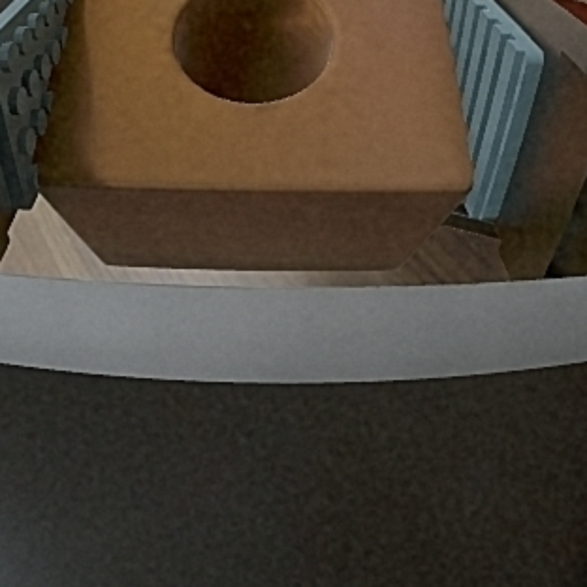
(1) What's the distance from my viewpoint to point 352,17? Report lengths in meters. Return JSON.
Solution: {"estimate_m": 0.068}
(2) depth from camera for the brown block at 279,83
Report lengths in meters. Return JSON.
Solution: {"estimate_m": 0.096}
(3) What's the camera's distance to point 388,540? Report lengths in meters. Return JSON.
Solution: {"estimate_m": 0.018}
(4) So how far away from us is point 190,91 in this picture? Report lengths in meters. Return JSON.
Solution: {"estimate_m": 0.065}
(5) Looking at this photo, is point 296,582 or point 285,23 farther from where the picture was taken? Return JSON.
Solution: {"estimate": "point 285,23"}
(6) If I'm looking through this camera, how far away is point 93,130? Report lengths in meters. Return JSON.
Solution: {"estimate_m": 0.063}
